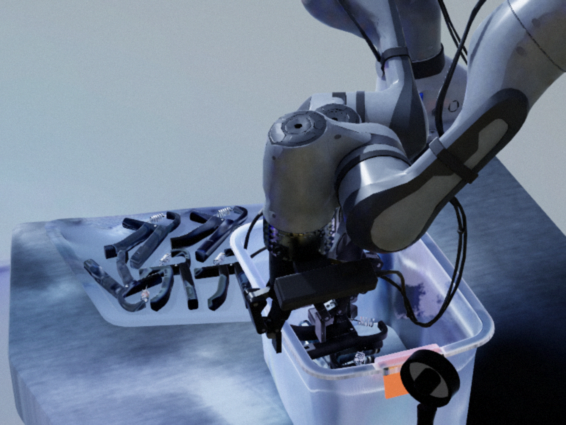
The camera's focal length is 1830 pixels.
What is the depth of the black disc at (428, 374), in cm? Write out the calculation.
Actual span: about 7.6 cm
Endpoints: (420, 349), (440, 407)
Span in pixels = sqrt((440 - 420)^2 + (407 - 349)^2) = 61 px
Distance from the camera = focal length * actual span / span in pixels = 1830 * 7.6 / 61 = 228.0 cm
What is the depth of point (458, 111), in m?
3.230
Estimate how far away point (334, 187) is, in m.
2.190
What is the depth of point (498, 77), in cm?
209.7
